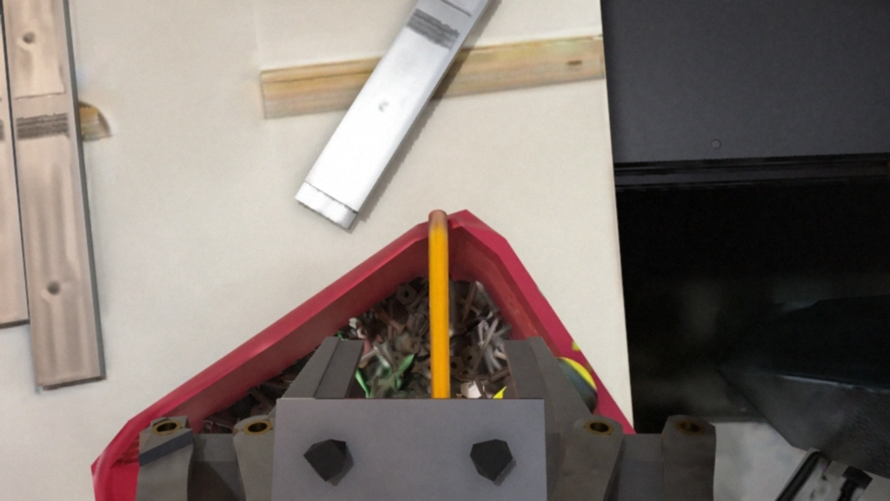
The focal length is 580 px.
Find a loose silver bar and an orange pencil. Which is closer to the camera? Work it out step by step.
Loose silver bar: at (426, 66), depth ≈ 30.8 cm
Orange pencil: at (440, 282), depth ≈ 22.8 cm
Depths: 22.8 < 30.8
Closer to the camera: orange pencil
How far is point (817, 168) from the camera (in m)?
0.689
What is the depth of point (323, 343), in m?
0.182
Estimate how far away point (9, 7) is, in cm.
31.9
